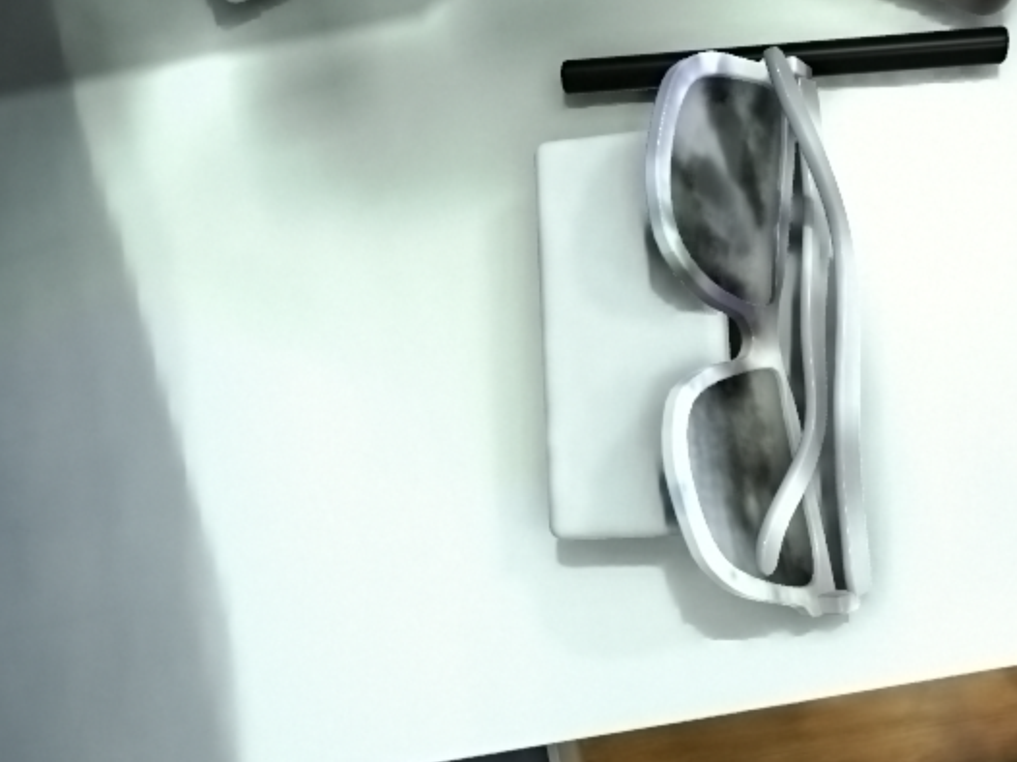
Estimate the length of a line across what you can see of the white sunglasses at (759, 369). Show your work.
Actual size ≈ 14.0 cm
Edges: (740, 58), (774, 603)
Size in pixels = √((774 - 740)² + (603 - 58)²) = 546 px
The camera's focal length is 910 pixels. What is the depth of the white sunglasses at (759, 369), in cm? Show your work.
Depth = focal length × actual size / size in pixels = 910 × 14.0 / 546 = 23.3 cm
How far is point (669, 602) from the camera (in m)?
0.26
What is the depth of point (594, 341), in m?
0.24
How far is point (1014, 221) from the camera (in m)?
0.25
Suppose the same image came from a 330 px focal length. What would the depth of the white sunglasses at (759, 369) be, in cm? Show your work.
Depth = focal length × actual size / size in pixels = 330 × 14.0 / 546 = 8.5 cm
